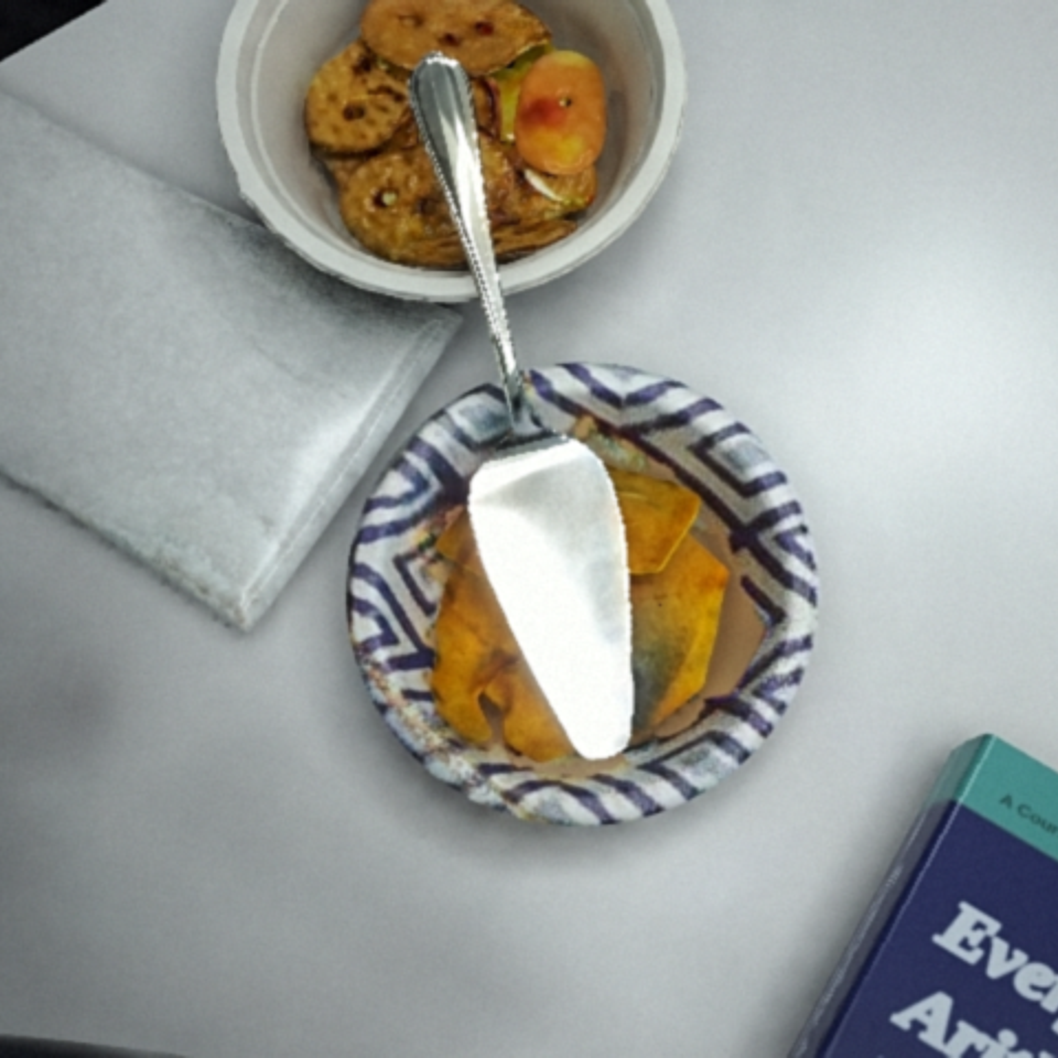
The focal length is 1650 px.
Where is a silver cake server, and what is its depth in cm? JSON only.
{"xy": [525, 534], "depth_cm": 53.5}
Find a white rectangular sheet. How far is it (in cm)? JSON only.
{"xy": [261, 424], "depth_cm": 55.9}
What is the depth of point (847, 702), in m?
0.56
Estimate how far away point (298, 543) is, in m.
0.55
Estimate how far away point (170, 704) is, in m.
0.55
